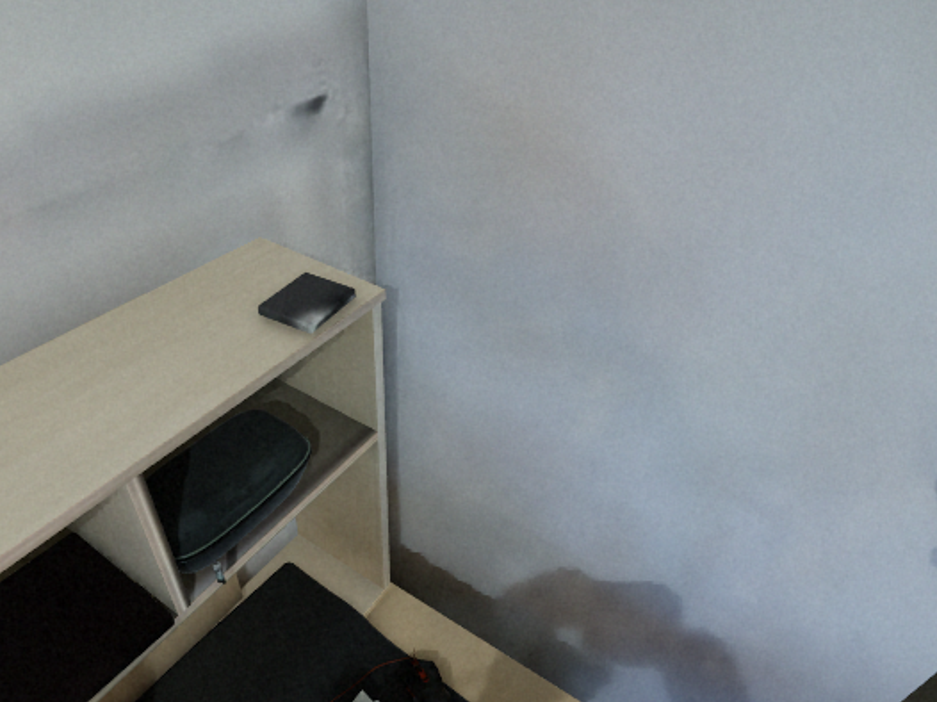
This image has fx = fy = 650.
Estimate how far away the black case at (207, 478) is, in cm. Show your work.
Physical size ≈ 14.4 cm
Edge pixels: (176, 455), (263, 518)
Size in pixels = √((263 − 176)² + (518 − 455)²) = 107 px
Distance = focal length × physical size ÷ size in pixels = 650 × 14.4 ÷ 107 = 87.5 cm
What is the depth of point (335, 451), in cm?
105.1
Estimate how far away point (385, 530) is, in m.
1.268
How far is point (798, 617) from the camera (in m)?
1.287
